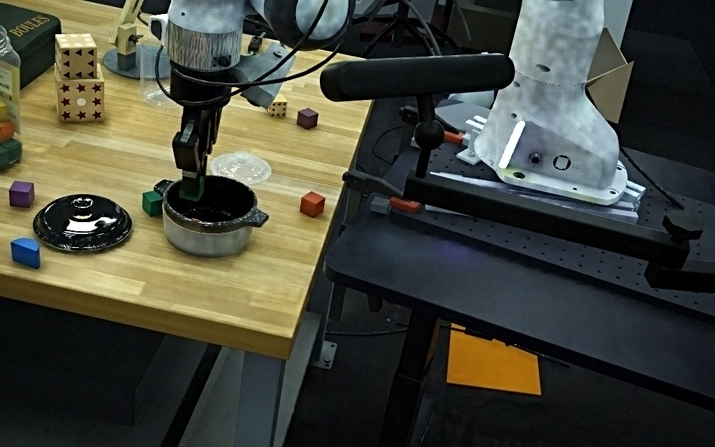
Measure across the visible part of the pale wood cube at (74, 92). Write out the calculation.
Physical size ≈ 7.5 cm
Edges: (55, 92), (104, 92)
Apparent size = 104 - 55 = 49 px
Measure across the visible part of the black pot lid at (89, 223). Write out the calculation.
Physical size ≈ 12.4 cm
Edges: (32, 223), (131, 223)
Apparent size = 131 - 32 = 99 px
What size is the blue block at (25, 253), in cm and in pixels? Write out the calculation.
Physical size ≈ 3.3 cm
Edges: (25, 238), (25, 265)
Apparent size = 265 - 238 = 27 px
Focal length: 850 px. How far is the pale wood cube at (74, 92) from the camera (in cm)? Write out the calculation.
Depth = focal length * physical size / apparent size = 850 * 7.5 / 49 = 130.1 cm
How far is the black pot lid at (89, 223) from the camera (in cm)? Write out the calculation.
Depth = focal length * physical size / apparent size = 850 * 12.4 / 99 = 106.5 cm
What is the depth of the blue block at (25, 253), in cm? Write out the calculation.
Depth = focal length * physical size / apparent size = 850 * 3.3 / 27 = 103.9 cm
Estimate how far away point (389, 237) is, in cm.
115.0
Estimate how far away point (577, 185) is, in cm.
117.7
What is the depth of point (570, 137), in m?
1.147
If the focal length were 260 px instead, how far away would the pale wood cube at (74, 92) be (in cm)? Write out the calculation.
Depth = focal length * physical size / apparent size = 260 * 7.5 / 49 = 39.8 cm
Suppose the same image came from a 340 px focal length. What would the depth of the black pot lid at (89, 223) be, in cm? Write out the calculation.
Depth = focal length * physical size / apparent size = 340 * 12.4 / 99 = 42.6 cm
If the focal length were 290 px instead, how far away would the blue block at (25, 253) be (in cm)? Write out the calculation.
Depth = focal length * physical size / apparent size = 290 * 3.3 / 27 = 35.4 cm
